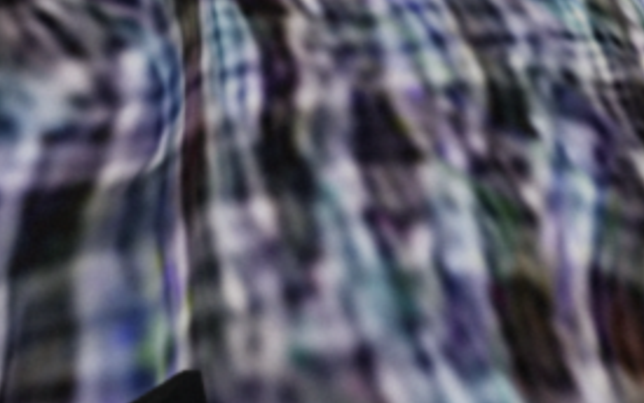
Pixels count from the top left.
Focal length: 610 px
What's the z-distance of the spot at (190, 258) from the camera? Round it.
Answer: 0.14 meters
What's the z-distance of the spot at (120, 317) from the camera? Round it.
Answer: 0.14 meters
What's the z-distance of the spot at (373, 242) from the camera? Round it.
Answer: 0.14 meters
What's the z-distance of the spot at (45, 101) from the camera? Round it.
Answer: 0.17 meters
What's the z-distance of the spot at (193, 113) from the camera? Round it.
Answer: 0.16 meters
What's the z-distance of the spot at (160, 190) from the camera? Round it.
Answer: 0.15 meters
